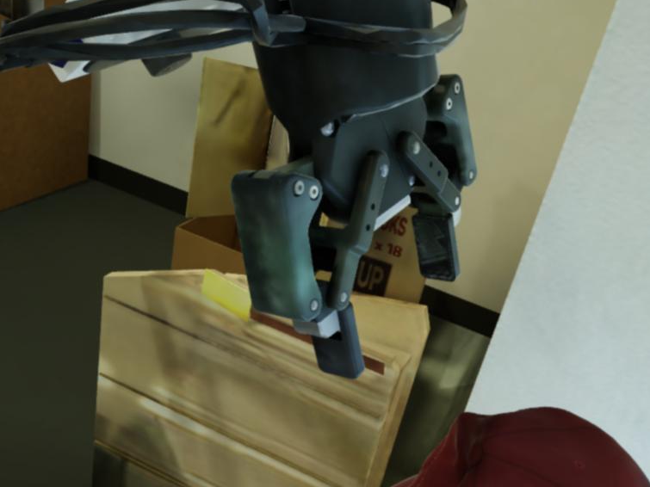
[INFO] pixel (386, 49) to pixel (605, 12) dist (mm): 2021
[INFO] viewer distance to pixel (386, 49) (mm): 221
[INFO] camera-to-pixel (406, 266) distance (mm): 1025
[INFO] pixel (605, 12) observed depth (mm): 2007
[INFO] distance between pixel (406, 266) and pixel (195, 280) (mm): 296
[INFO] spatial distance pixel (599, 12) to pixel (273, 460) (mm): 1585
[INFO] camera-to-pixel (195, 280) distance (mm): 1013
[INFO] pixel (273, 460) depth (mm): 1067
